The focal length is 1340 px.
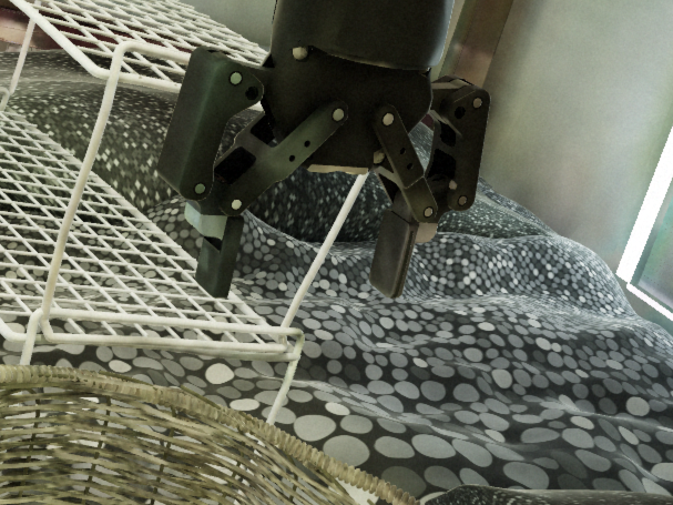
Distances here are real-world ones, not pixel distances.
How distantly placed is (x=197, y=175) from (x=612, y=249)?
1.68 metres

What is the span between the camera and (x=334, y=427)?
1.25m

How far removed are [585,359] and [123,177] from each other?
610 mm

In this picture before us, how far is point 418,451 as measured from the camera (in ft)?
4.08

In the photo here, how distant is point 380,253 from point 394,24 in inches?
5.27

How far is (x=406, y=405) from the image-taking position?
1.41 metres

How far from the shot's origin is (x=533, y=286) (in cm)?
189.9

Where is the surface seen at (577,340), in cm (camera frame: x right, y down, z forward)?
(30.6, 11.2, 169.6)

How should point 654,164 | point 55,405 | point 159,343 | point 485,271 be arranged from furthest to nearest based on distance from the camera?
point 654,164, point 485,271, point 159,343, point 55,405

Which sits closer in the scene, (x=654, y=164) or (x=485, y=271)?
(x=485, y=271)

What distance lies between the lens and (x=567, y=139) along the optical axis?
7.440ft

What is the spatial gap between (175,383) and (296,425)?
0.393ft

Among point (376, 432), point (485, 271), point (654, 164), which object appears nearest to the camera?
point (376, 432)

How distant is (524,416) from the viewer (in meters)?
1.46

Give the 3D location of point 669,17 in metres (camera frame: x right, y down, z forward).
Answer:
(0.524, -0.371, 2.089)

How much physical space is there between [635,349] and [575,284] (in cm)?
20.0

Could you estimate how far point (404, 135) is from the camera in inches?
23.12

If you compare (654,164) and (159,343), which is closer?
(159,343)

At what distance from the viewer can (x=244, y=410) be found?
4.101ft

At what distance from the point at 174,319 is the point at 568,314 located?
3.154 feet

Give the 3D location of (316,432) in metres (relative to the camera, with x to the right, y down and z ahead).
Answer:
(-0.018, 0.166, 1.240)

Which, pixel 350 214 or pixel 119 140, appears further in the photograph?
pixel 350 214

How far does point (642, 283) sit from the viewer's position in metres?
2.06
